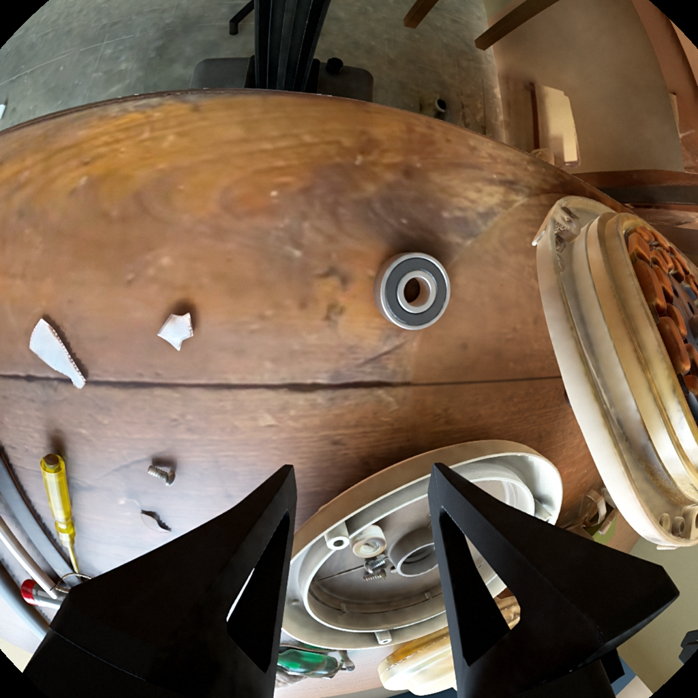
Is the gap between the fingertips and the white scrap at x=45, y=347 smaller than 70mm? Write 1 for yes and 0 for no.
0
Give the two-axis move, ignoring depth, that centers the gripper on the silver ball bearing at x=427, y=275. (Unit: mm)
right by 27, up by 59
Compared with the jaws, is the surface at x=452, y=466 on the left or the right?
right
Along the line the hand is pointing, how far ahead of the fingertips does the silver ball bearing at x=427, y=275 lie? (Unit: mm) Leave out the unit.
51
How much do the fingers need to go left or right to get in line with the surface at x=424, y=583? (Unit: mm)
right by 55
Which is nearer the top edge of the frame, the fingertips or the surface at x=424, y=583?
the fingertips
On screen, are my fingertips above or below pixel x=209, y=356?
below
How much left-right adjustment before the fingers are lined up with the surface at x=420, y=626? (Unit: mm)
right by 55
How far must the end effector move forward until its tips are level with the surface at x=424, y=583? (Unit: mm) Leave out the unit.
49
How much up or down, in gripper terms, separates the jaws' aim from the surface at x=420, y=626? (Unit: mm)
down by 206
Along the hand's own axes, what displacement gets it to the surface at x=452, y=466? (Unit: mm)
right by 38, down by 14, forward by 21
